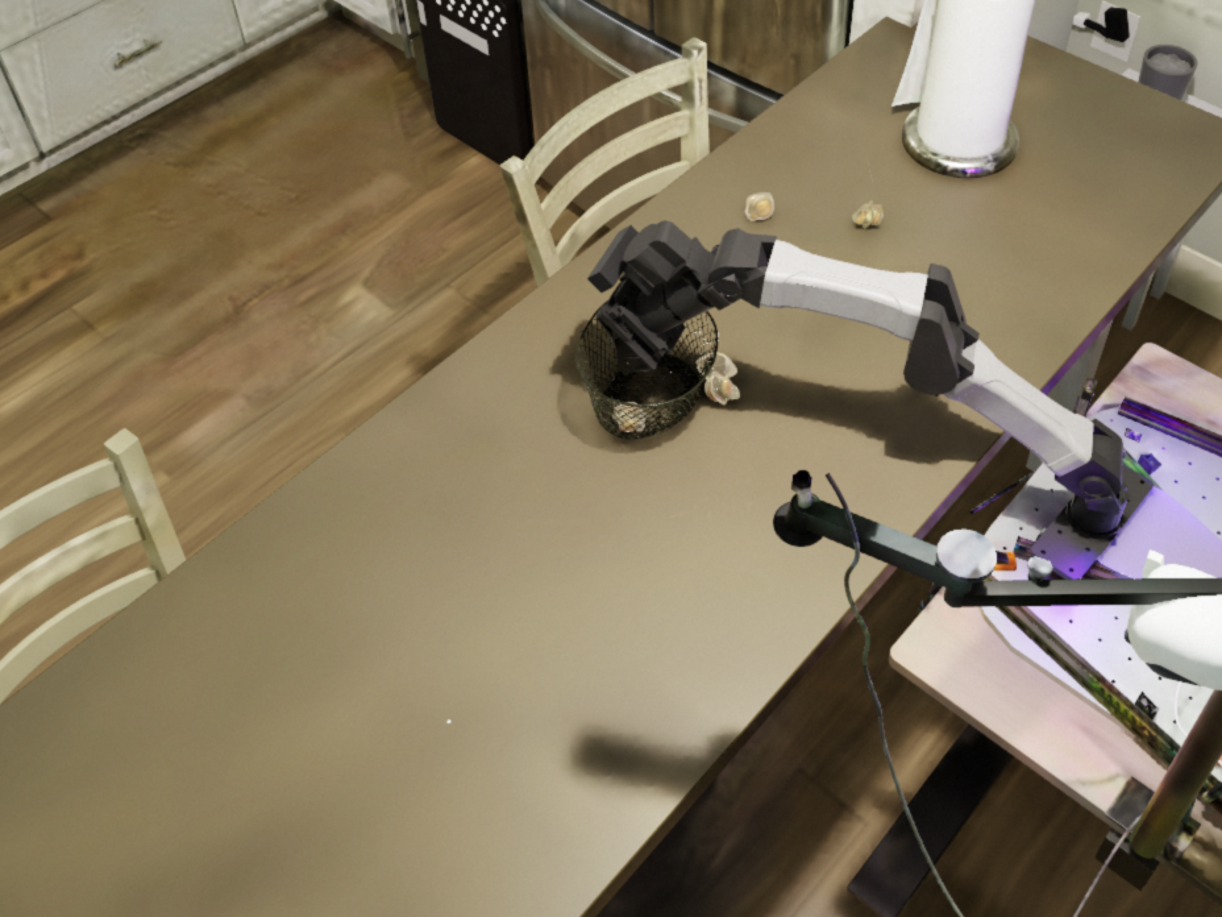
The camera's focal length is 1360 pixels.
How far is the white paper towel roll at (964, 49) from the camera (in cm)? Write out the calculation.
Actual size ≈ 17.1 cm
Edge pixels: (914, 38), (1021, 63)
Size in the image = √((1021 - 914)² + (63 - 38)²) = 110 px
Distance from the camera = focal length · actual size / size in the image = 1360 · 17.1 / 110 = 211.4 cm
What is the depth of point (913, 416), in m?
1.758
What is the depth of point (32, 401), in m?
2.982
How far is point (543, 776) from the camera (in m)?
1.429
